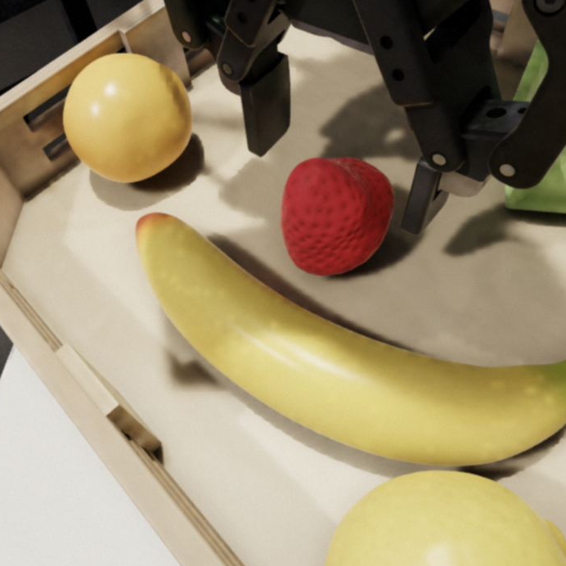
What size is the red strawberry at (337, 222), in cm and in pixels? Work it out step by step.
Real size: about 4.5 cm
Edges: (337, 158), (337, 274)
Size in pixels = 274 - 158 = 116 px
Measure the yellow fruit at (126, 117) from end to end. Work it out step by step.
Real size: about 5.7 cm
Edges: (69, 89), (185, 147)
Size in pixels = sqrt((185 - 69)^2 + (147 - 89)^2) = 130 px
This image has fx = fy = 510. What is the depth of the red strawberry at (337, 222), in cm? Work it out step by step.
Depth = focal length * real size / size in pixels = 510 * 4.5 / 116 = 19.8 cm
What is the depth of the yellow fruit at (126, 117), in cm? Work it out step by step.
Depth = focal length * real size / size in pixels = 510 * 5.7 / 130 = 22.4 cm
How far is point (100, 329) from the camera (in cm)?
22.5
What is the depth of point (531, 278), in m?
0.20
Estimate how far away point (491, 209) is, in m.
0.22
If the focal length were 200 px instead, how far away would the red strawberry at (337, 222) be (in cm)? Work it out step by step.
Depth = focal length * real size / size in pixels = 200 * 4.5 / 116 = 7.8 cm
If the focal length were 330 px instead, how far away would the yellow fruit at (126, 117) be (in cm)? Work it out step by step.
Depth = focal length * real size / size in pixels = 330 * 5.7 / 130 = 14.5 cm
